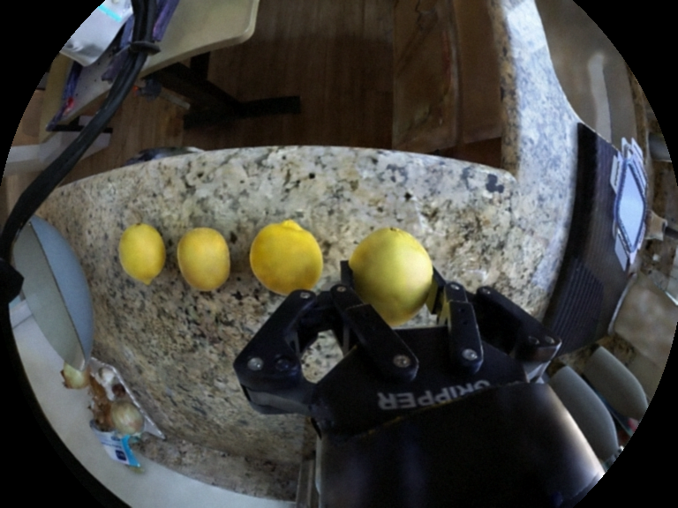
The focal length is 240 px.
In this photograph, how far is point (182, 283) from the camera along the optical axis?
0.25m

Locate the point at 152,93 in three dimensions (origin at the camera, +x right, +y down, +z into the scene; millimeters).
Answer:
(-320, -276, 251)

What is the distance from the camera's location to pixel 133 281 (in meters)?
0.25

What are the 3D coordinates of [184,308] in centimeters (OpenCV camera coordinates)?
(-20.1, 7.1, 26.0)

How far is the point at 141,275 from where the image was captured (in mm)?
194

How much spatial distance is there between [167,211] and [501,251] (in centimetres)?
39.4

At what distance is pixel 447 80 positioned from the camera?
37.6 cm

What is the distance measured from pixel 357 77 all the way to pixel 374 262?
3.817 feet

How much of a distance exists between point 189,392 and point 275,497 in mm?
313

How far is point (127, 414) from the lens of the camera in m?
0.28

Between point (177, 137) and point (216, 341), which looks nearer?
point (216, 341)

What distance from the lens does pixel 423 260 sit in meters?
0.13

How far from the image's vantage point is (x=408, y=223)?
0.750 ft

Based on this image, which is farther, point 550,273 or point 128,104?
point 128,104

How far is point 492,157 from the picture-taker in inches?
11.75

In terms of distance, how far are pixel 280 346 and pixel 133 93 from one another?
6.034 feet
